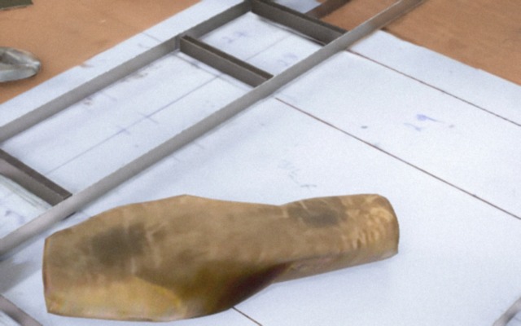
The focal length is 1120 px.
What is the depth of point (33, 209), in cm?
50.8
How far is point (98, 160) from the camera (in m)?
0.540
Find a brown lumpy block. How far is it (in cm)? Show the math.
Pixel: (128, 275)
Edge pixels: (43, 281), (397, 220)
Apparent span = √((397 − 43)² + (281 − 220)²) = 359 px
Real span ≈ 14.5 cm
Distance from the camera = focal length × real span / apparent span = 1120 × 14.5 / 359 = 45.2 cm
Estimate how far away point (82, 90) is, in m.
0.579
